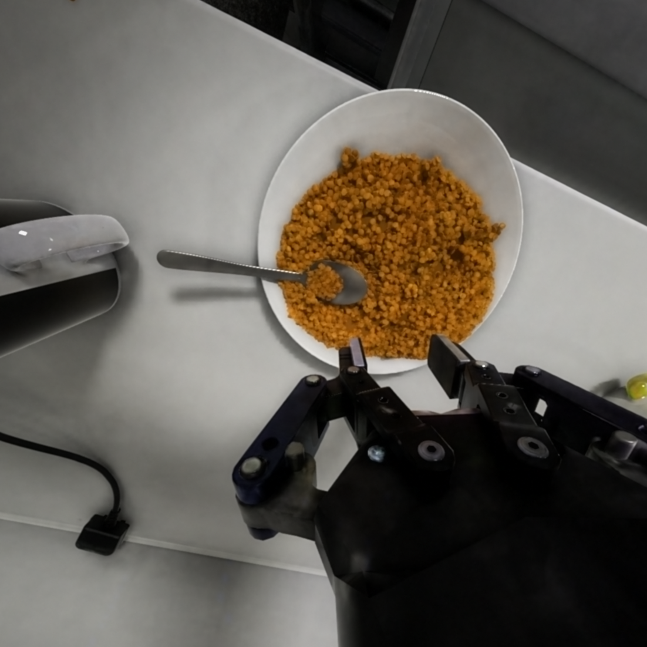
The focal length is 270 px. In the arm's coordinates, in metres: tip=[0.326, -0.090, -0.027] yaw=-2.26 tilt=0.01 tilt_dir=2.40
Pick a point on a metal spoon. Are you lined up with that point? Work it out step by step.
Metal spoon: pixel (169, 258)
Spot straight below the gripper: (379, 317)
Gap right in the picture ≈ -0.145 m
Gap up in the picture ≈ 0.057 m
Picture right, in the arm's axes = (cos(yaw), sin(yaw)) = (cos(-2.26), sin(-2.26)) = (-0.636, -0.772)
Picture up, in the arm's axes = (-sin(yaw), cos(yaw)) = (0.772, -0.636)
Move = gap right · picture right + gap up · picture up = -0.145 · (-0.636, -0.772) + 0.057 · (0.772, -0.636) = (0.136, 0.076) m
New position = tip + move = (0.326, -0.090) + (0.136, 0.076) = (0.462, -0.014) m
Length of the move = √(0.136² + 0.076²) = 0.156 m
Lined up (within 0.02 m)? 0.156 ≥ 0.02, so no
